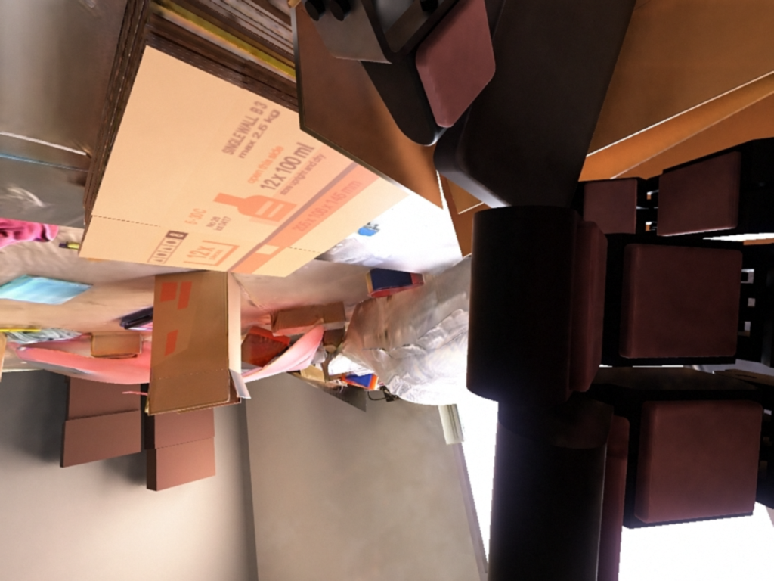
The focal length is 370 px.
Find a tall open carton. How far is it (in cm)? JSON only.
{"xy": [194, 364], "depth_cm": 76.3}
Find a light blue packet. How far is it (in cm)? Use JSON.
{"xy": [51, 286], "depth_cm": 75.1}
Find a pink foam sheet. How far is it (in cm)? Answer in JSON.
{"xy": [107, 366], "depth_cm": 120.9}
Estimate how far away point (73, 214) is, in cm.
48.9
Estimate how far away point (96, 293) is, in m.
0.850
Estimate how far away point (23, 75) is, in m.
0.300
